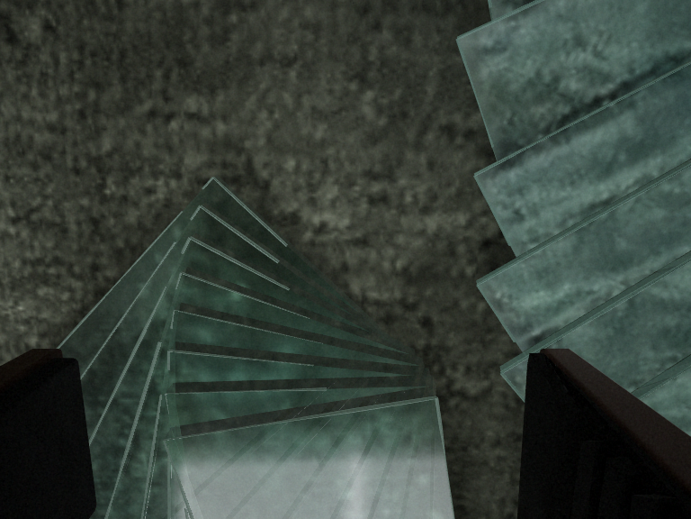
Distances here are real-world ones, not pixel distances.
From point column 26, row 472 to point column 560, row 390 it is 7 centimeters.
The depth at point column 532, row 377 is 6 centimeters.
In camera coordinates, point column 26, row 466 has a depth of 6 centimeters.
